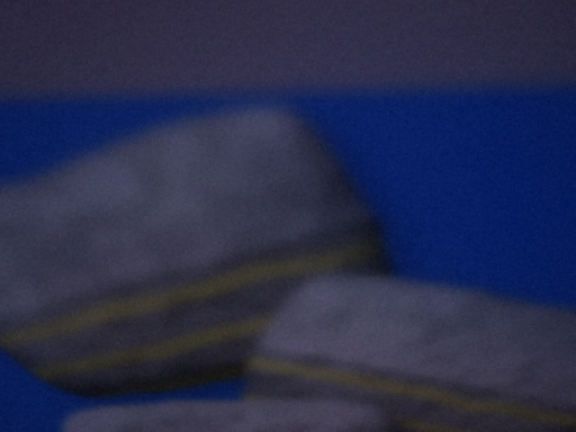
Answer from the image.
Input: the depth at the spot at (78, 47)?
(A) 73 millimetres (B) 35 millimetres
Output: B
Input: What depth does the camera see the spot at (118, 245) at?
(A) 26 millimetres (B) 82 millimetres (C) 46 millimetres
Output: C
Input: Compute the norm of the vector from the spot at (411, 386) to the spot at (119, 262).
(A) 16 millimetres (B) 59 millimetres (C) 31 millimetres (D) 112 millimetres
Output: C
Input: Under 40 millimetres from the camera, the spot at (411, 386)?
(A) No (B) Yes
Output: A
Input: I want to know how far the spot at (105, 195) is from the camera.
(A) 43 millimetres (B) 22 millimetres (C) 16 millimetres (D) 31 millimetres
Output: A
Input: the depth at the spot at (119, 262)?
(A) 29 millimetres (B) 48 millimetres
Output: B
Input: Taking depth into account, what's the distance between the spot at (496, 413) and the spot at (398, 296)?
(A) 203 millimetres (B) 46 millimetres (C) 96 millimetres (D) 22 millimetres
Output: D
